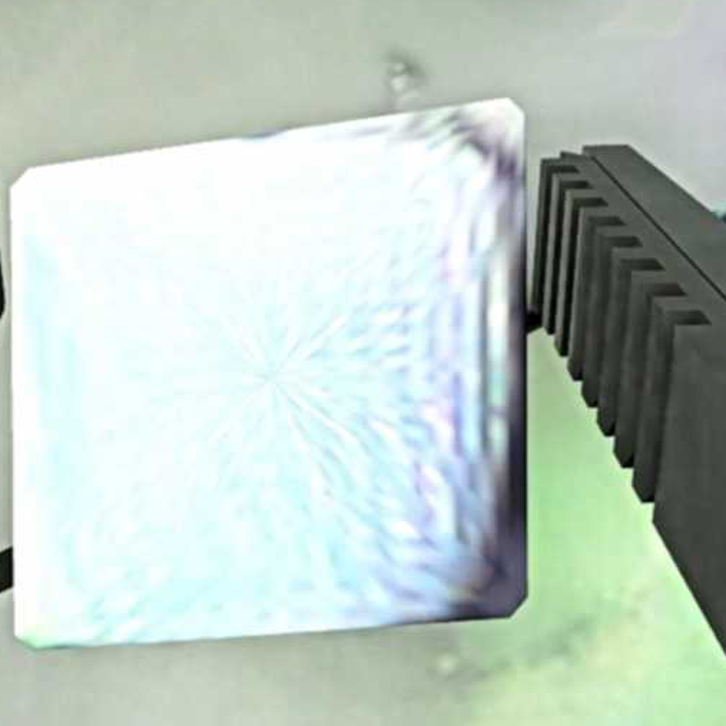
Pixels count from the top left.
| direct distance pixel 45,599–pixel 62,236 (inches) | 1.1 |
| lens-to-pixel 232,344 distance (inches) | 3.8 |
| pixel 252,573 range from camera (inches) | 3.8 |
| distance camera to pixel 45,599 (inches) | 3.7 |
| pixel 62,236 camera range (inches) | 3.8 |
